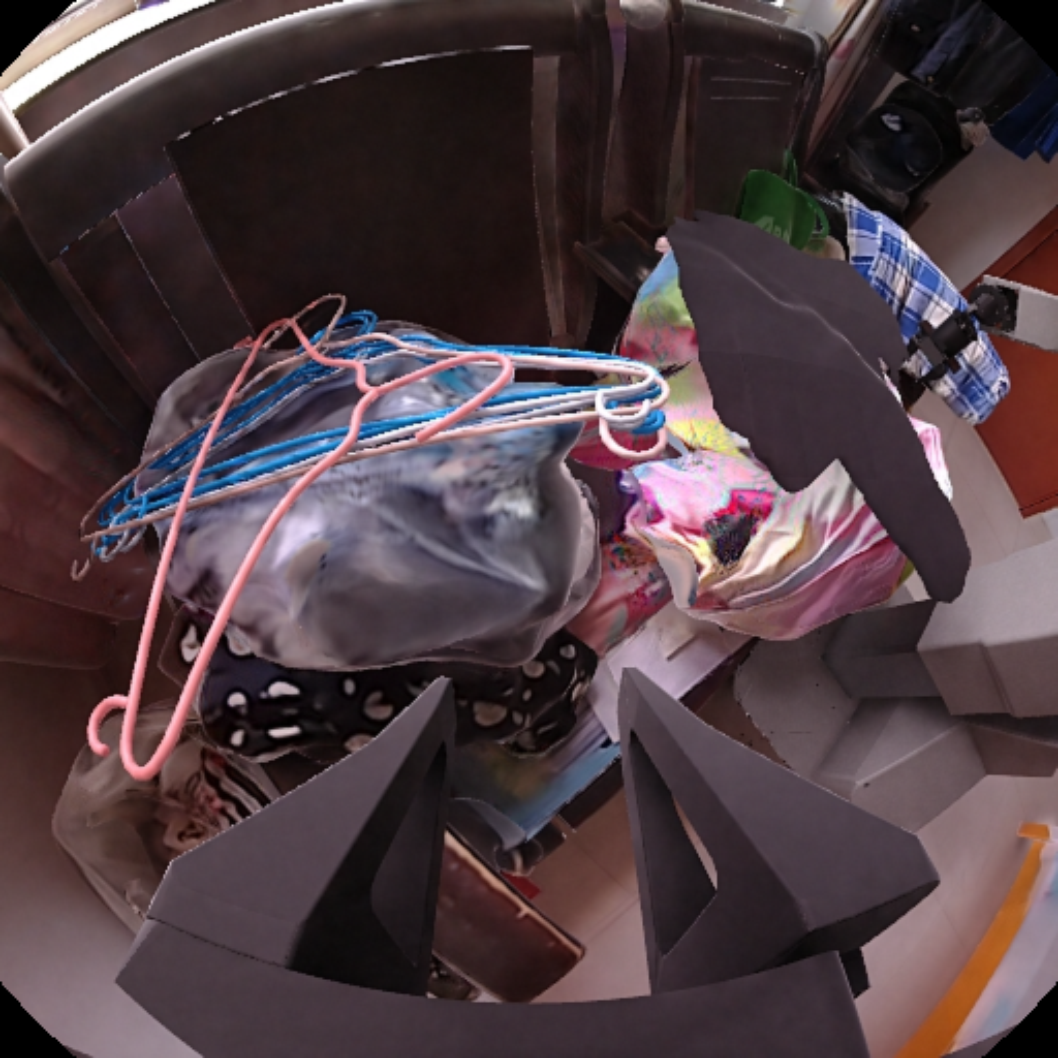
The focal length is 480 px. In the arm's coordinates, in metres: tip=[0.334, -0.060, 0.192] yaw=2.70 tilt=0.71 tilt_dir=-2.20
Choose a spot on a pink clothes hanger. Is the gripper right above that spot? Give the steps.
Pink clothes hanger: at (164, 567)
Going straight down, the gripper lands at: (477, 670)
Error right in the image ≈ -0.170 m
Error up in the image ≈ 0.042 m
Image right, in the arm's axes = (cos(yaw), sin(yaw)) = (cos(2.70), sin(2.70)) = (-0.904, 0.427)
Image up, in the arm's axes = (-sin(yaw), cos(yaw)) = (-0.427, -0.904)
Move = error right * image right + error up * image up = -0.170 * (-0.904, 0.427) + 0.042 * (-0.427, -0.904) = (0.136, -0.111) m
New position = tip + move = (0.334, -0.060) + (0.136, -0.111) = (0.470, -0.171) m
Length of the move = sqrt(0.136^2 + (-0.111)^2) = 0.176 m
Lined up (within 0.02 m)? 0.176 >= 0.02, so no
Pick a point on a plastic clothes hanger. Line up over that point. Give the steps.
Plastic clothes hanger: at (600, 397)
Going straight down, the gripper lands at: (477, 670)
Error right in the image ≈ 0.048 m
Error up in the image ≈ 0.133 m
Image right, in the arm's axes = (cos(yaw), sin(yaw)) = (cos(2.70), sin(2.70)) = (-0.904, 0.427)
Image up, in the arm's axes = (-sin(yaw), cos(yaw)) = (-0.427, -0.904)
Move = error right * image right + error up * image up = 0.048 * (-0.904, 0.427) + 0.133 * (-0.427, -0.904) = (-0.100, -0.100) m
New position = tip + move = (0.334, -0.060) + (-0.100, -0.100) = (0.234, -0.160) m
Length of the move = sqrt((-0.100)^2 + (-0.100)^2) = 0.141 m
Already lined up (within 0.02 m)? 0.141 >= 0.02, so no
